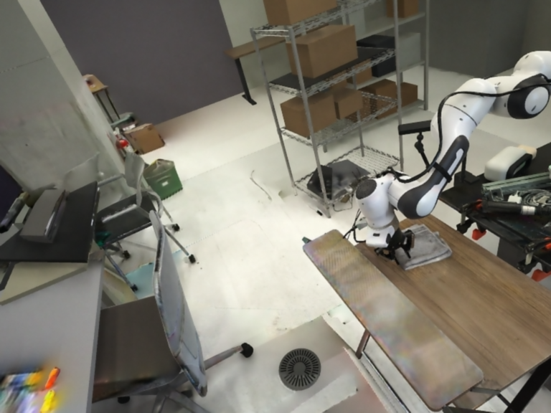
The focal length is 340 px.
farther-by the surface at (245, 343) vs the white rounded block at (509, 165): 52 centimetres
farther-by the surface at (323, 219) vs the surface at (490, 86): 169 centimetres
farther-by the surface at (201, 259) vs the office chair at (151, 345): 114 centimetres
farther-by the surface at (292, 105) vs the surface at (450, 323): 138 centimetres
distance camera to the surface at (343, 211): 263 centimetres
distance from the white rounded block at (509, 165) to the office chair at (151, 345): 164 centimetres
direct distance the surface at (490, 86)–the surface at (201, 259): 214 centimetres
